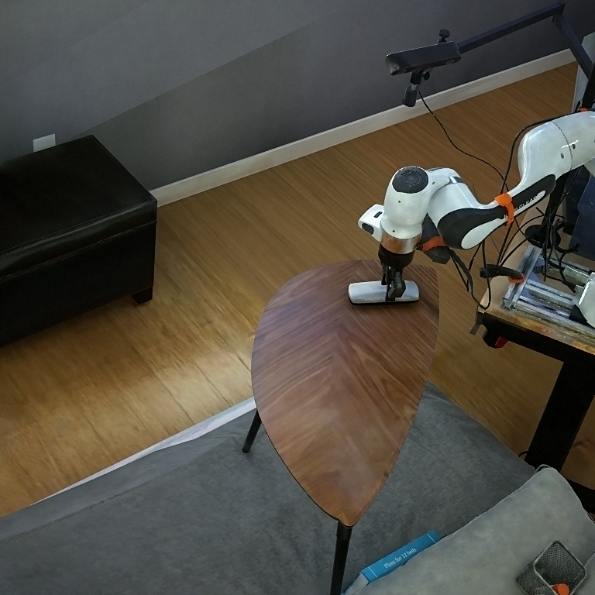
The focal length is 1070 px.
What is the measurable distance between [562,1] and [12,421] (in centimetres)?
201.8

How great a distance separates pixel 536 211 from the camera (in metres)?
3.136

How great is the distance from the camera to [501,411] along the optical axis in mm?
3576

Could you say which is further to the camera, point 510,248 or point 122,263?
point 122,263

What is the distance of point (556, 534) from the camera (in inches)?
93.19

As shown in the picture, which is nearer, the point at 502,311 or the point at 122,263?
the point at 502,311

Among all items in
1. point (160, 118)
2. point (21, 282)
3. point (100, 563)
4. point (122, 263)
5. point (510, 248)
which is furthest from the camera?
point (160, 118)

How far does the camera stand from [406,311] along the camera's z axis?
7.889 ft

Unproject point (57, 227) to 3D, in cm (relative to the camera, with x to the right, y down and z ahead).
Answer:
(-73.6, -21.5, 329.9)

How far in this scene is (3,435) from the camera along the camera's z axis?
3.261 m

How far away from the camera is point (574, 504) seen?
2.450 m

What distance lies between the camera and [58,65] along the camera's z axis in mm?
3458

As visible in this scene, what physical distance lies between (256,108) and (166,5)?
2.234 feet

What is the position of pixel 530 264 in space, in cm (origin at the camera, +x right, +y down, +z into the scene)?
(62.8, -8.9, 289.9)

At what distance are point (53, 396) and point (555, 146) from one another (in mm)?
1894

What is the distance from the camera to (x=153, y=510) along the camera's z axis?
100.16 inches

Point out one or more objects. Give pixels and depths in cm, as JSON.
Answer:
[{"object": "wooden table", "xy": [328, 361], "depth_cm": 228.1}, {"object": "gray pen holder", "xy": [528, 578], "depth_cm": 221.3}]

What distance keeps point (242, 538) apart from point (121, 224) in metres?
1.304
